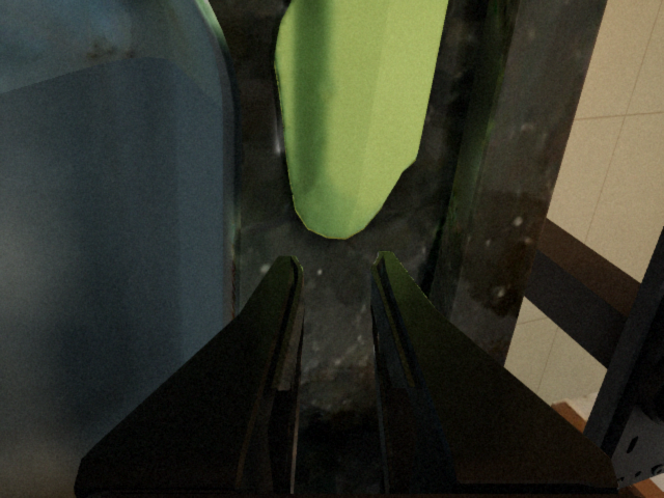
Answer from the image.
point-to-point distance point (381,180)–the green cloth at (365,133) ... 1.0 inches
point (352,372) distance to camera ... 13.1 inches
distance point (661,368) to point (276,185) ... 10.2 inches
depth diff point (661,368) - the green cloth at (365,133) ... 4.9 inches
